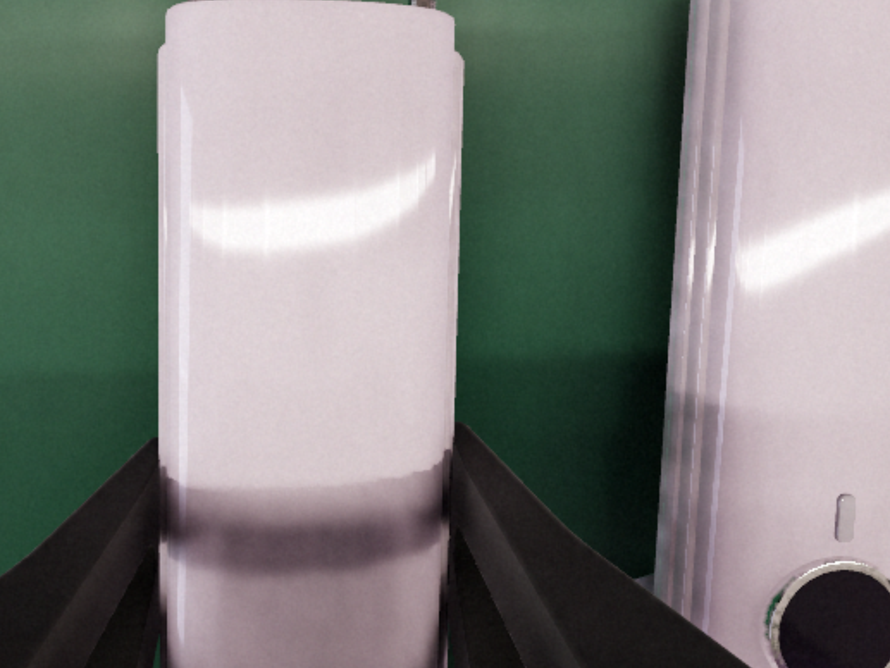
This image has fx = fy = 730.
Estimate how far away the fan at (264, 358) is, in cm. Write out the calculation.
Real size ≈ 3.8 cm
Edge pixels: (158, 358), (455, 358)
Apparent size = 455 - 158 = 297 px
Distance = focal length × real size / apparent size = 730 × 3.8 / 297 = 9.3 cm
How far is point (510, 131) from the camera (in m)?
0.132
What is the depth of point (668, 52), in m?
0.130
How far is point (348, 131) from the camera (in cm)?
8.5
